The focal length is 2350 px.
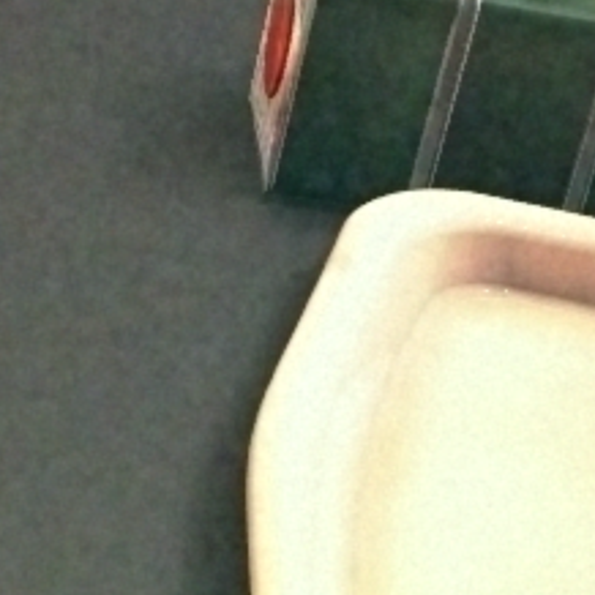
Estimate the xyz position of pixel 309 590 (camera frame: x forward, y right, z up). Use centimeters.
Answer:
(24.2, 0.1, -3.0)

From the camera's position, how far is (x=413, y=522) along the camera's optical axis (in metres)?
0.274

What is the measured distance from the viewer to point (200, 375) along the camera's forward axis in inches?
11.76

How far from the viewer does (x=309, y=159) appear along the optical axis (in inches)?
13.53

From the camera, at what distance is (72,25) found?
0.389 meters

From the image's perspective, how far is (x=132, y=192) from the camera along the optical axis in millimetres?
340

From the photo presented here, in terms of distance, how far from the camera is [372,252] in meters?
0.312

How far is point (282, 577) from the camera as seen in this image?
24.1 cm

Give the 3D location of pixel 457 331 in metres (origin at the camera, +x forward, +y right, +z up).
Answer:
(0.318, 0.021, -0.005)

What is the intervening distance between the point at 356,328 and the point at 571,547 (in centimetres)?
4.1

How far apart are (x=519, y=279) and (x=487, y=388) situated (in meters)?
0.030

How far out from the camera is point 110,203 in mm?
335

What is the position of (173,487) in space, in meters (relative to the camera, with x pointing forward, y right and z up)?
(0.275, -0.015, -0.022)

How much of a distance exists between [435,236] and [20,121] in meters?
0.069

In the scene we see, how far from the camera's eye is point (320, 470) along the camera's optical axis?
26.5cm
